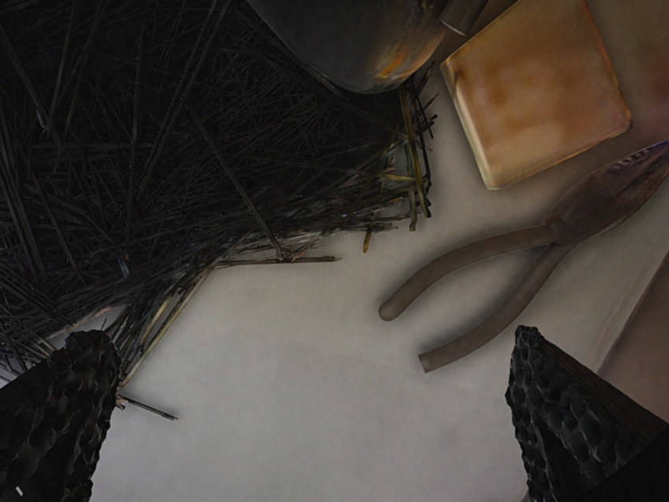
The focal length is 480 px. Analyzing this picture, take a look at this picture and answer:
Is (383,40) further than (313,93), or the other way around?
(313,93)

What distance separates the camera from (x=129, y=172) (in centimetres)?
22.2

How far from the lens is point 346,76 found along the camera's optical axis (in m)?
0.208

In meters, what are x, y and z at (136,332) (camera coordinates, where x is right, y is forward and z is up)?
(-0.096, 0.230, -0.040)

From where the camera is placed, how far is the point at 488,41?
212 mm

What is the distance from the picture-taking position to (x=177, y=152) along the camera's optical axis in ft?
0.724

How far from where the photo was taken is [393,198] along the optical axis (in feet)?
0.768

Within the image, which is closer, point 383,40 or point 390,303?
point 383,40

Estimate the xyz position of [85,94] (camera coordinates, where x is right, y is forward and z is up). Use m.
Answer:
(-0.112, 0.214, 0.071)

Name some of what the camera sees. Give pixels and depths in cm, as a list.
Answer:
- pliers (567,224): 22.9 cm
- square block (508,103): 21.7 cm

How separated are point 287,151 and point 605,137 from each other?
147mm

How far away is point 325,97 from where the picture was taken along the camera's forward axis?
8.86 inches

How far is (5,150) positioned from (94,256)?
0.058m

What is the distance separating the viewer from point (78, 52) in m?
0.199

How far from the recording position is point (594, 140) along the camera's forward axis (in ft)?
0.734

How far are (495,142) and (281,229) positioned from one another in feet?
0.347
